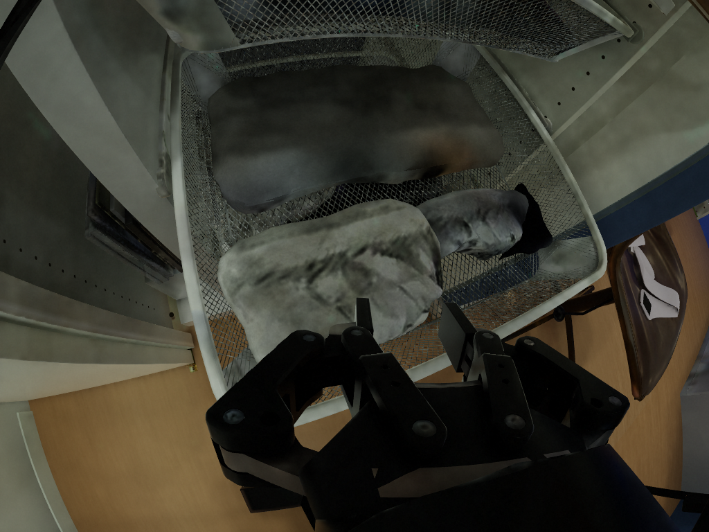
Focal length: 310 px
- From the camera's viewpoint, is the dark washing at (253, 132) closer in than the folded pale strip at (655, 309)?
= Yes.
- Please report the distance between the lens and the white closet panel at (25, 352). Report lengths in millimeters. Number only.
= 168
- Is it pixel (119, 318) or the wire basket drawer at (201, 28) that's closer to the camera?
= wire basket drawer at (201, 28)
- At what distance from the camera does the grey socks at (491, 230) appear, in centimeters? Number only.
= 31.1
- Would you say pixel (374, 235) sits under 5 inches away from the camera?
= No.
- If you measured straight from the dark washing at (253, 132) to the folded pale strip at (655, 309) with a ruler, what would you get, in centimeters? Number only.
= 87.5
